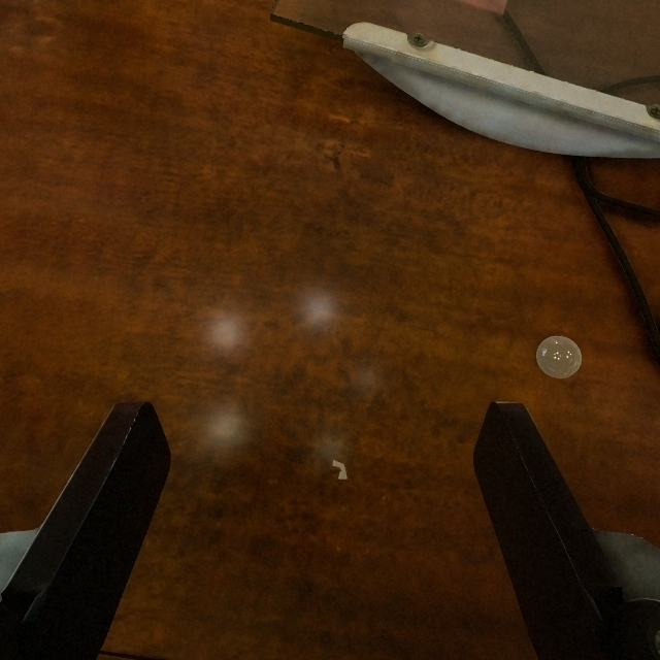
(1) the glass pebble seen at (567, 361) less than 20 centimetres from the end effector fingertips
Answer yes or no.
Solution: yes
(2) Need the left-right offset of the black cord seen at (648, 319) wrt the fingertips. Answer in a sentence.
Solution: Measured left/right from the fingertips, the black cord seen at (648, 319) sits 16.5 centimetres right.
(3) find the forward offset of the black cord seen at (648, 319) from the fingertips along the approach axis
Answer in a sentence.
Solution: The gripper's remaining advance to be level with the black cord seen at (648, 319) is 10.4 centimetres.
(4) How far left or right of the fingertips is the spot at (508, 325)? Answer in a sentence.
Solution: With respect to the gripper tips, the lateral displacement of the spot at (508, 325) is 9.5 centimetres right.
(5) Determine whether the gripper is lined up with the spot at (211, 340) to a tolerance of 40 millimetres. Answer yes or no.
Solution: no
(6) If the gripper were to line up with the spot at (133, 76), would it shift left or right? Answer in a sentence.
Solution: The lateral correction needed for the spot at (133, 76) is to the left.
